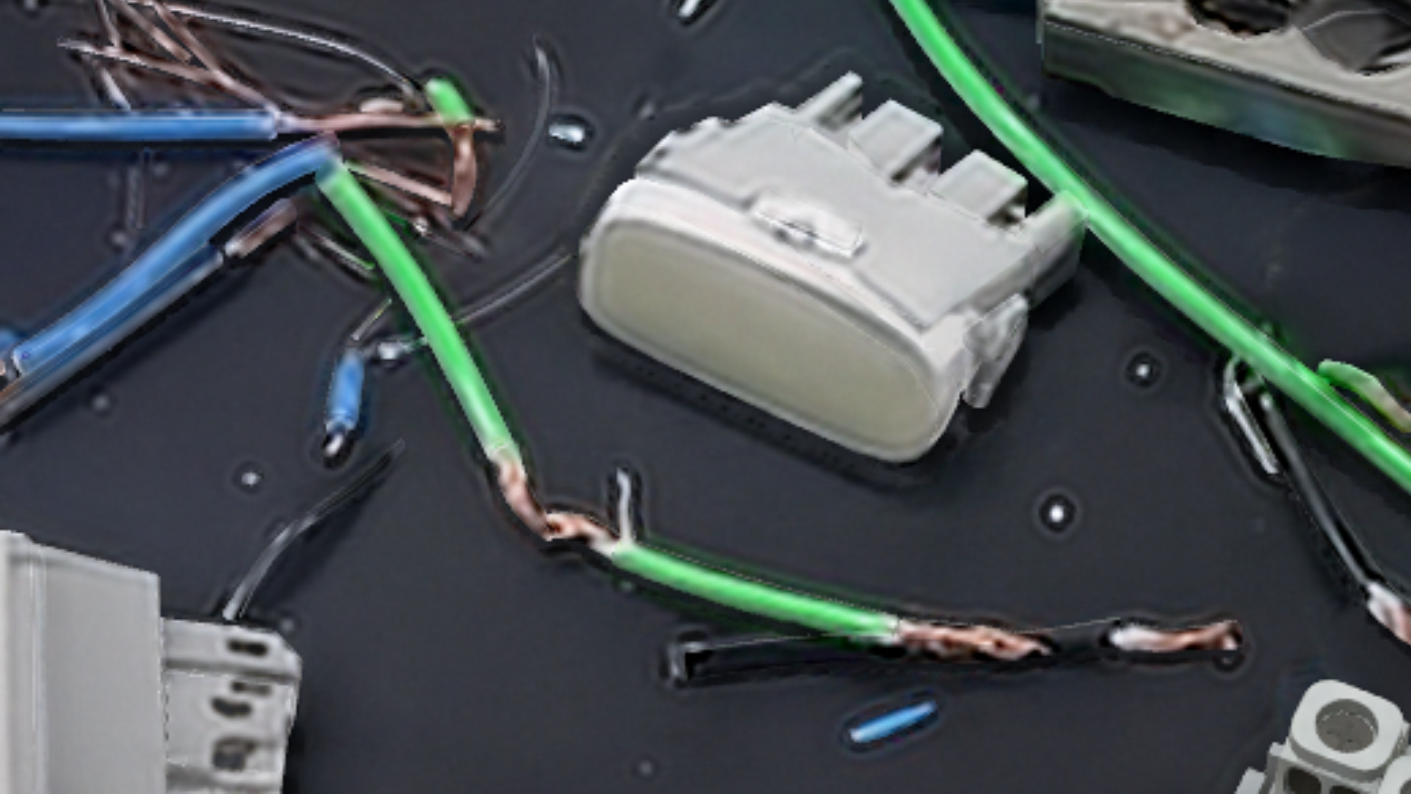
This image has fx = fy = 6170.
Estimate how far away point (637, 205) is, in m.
0.63
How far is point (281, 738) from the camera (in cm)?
59.3
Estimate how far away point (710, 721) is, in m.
0.61
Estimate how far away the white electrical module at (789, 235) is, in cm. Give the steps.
True size ~ 4.3 cm
Edge pixels: (646, 157), (1013, 358)
Size in the image = sqrt((1013 - 646)**2 + (358 - 157)**2) = 418 px
Distance = focal length * true size / size in the image = 6170 * 4.3 / 418 = 63.5 cm
